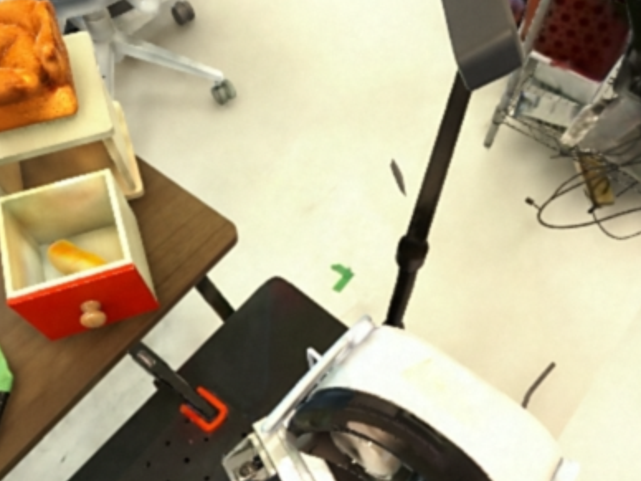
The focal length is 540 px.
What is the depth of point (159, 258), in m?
0.598
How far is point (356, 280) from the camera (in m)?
1.393
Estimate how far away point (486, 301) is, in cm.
137.3
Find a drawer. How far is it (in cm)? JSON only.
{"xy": [106, 215], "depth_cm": 59.1}
